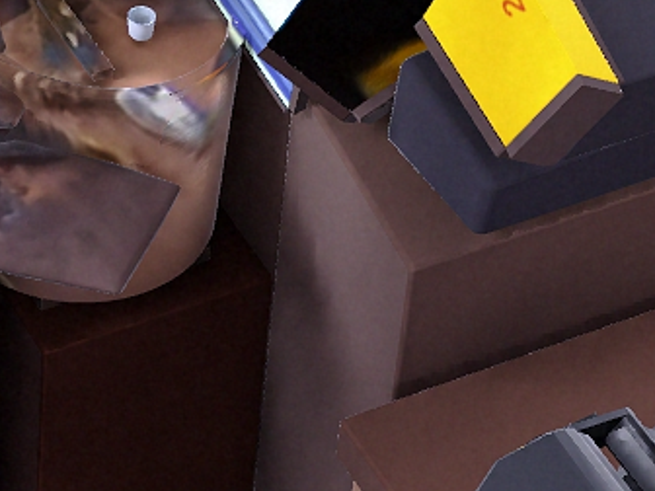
1. is the yellow box located at (x=515, y=71) further away than 2 m from cam
yes
2. Along the viewing direction, how far away is the spot at pixel (x=182, y=115), in meters?
2.88 m
3. What's the depth to the spot at pixel (x=572, y=384), in meters?
2.84 m
4. how far away is the brown angular slab located at (x=18, y=230) from the camera in this shot
Give it in meters.
2.81 m
5. distance camera the spot at pixel (x=476, y=262)
Give it in meters.
2.79 m
6. what is distance of the spot at pixel (x=57, y=419) to the camera
Give it in meters.
3.05 m
7. Estimate the distance between the camera and the spot at pixel (x=615, y=137). Give it in meters.
2.78 m
8. Please report the distance between the lens and the spot at pixel (x=404, y=437). Give it in meters.
2.79 m
